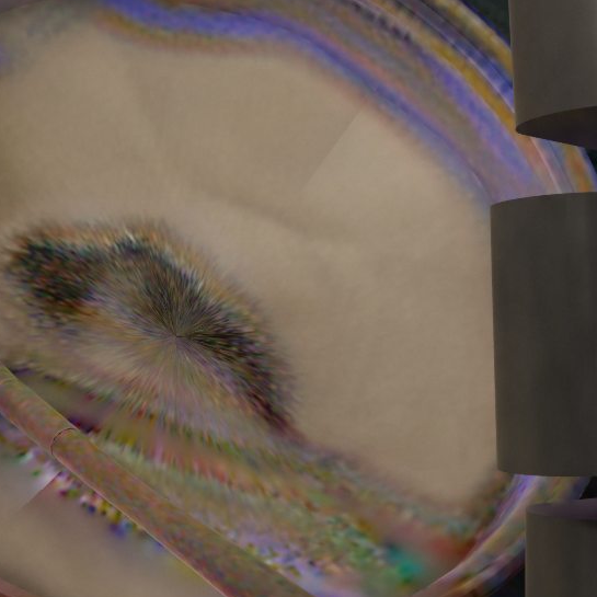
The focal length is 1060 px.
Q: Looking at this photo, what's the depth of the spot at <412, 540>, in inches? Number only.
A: 6.6
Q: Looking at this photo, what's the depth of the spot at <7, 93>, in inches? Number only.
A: 7.5
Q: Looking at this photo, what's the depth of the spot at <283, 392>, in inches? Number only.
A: 7.5
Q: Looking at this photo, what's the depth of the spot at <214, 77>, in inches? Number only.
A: 8.0
